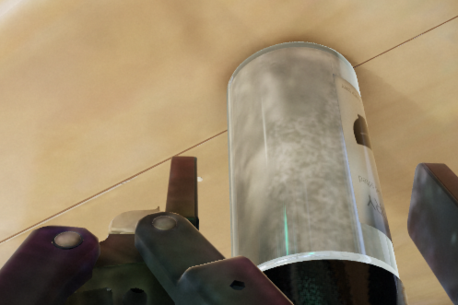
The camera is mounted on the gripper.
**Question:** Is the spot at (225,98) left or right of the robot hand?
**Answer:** left

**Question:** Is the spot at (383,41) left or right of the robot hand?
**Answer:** right

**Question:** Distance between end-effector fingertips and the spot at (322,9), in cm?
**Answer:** 5.2 centimeters

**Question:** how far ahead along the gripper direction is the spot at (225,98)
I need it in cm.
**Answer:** 4.7 centimeters

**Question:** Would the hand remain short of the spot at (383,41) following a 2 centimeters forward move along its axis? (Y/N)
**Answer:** Y

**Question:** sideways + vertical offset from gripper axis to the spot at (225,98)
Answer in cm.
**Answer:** left by 1.9 centimeters / up by 1.1 centimeters

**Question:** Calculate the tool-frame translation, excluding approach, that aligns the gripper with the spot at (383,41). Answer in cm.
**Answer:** right by 2.9 centimeters / up by 3.3 centimeters

